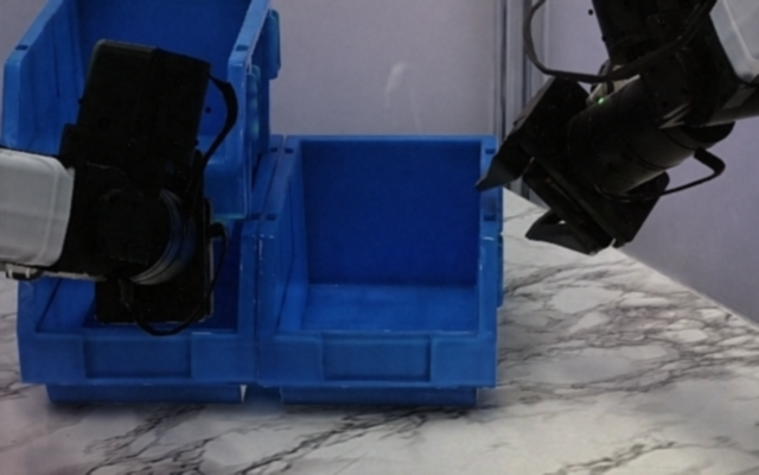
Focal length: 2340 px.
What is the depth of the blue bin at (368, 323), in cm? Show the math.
Real size ≈ 15.6 cm
Opposite edges: (257, 271), (503, 271)
Size in pixels = 503 − 257 = 246 px
Depth = focal length × real size ÷ size in pixels = 2340 × 15.6 ÷ 246 = 148.4 cm
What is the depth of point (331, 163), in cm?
167.2
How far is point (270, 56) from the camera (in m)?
1.61
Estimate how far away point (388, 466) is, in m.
1.43
